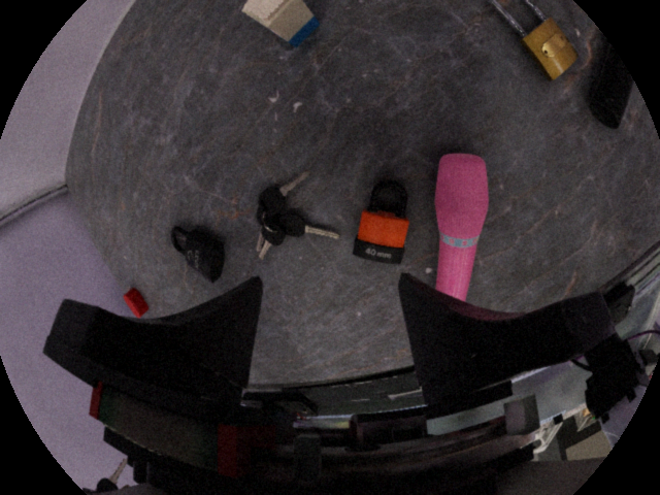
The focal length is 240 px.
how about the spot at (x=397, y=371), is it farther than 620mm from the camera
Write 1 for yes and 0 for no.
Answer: 0
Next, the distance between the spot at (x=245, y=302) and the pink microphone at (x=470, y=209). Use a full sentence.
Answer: The direct distance between the spot at (x=245, y=302) and the pink microphone at (x=470, y=209) works out to 160mm.
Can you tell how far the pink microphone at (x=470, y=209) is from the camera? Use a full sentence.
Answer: The camera is separated from the pink microphone at (x=470, y=209) by 151mm.
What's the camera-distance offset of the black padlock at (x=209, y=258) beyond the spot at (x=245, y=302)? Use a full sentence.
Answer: Seen from the camera, the black padlock at (x=209, y=258) lies further off than the spot at (x=245, y=302) by about 134mm.
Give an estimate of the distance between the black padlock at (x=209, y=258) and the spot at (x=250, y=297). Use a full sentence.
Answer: The spot at (x=250, y=297) lies at a distance from the black padlock at (x=209, y=258) of about 159mm.
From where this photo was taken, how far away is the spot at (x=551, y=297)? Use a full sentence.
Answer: From the look of it, the spot at (x=551, y=297) is 206mm from the camera.
